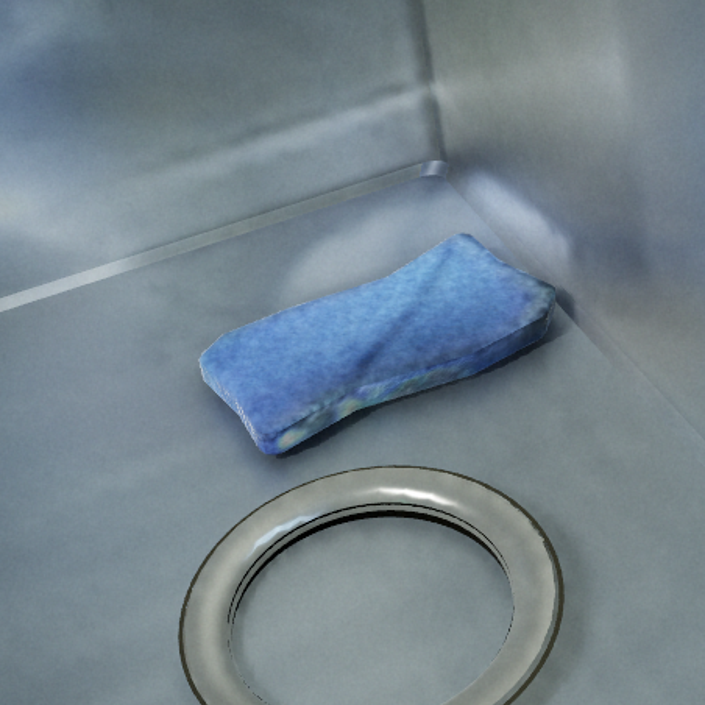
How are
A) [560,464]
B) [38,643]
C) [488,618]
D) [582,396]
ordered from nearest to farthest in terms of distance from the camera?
1. [488,618]
2. [38,643]
3. [560,464]
4. [582,396]

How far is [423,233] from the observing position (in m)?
0.553

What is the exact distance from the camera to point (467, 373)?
0.456 meters

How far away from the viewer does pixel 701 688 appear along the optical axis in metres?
0.326

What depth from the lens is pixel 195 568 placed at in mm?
400

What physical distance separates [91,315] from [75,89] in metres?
0.099

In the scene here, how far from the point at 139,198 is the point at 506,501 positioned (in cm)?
26.2

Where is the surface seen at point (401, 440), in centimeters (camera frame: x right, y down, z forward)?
(1.8, 3.2, 43.6)

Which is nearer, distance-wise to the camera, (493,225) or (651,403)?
(651,403)

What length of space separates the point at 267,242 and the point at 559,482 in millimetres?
223

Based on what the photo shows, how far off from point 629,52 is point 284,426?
0.551ft

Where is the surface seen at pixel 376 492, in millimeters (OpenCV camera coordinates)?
(8, 46, 401)

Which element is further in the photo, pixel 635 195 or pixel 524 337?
pixel 524 337

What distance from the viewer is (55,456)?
1.531 feet

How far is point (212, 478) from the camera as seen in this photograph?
43.8cm

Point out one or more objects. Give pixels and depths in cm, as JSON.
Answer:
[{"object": "blue sponge", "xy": [398, 312], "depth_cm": 47.7}]

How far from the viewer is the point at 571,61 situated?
0.409m

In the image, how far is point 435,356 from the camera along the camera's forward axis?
449 millimetres
